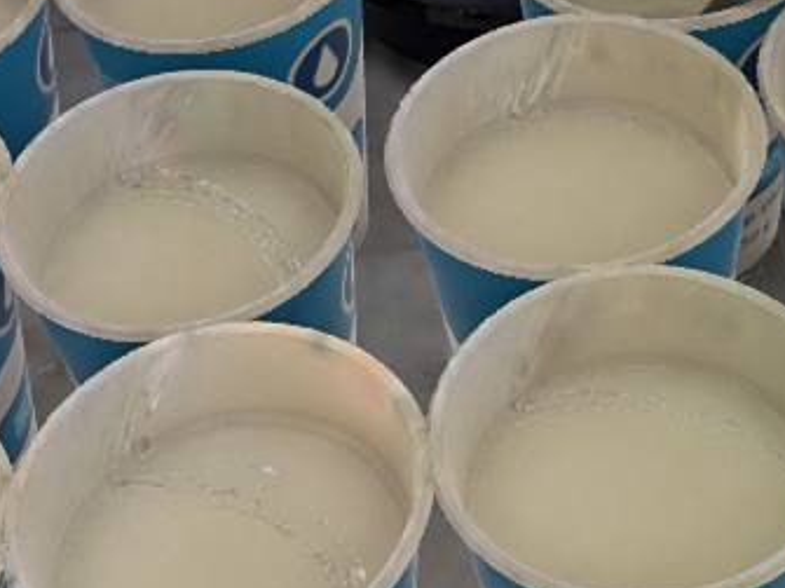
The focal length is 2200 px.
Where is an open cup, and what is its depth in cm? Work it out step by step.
Location: (633, 97)
Endpoints: (400, 210), (763, 115)
Size in pixels = √((763 - 400)² + (210 - 115)²) = 375 px
Actual size ≈ 7.0 cm
Distance from the camera = focal length · actual size / size in pixels = 2200 · 7.0 / 375 = 41.1 cm
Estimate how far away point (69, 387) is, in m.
0.50
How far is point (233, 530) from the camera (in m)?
0.38
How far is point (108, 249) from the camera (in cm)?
43.8
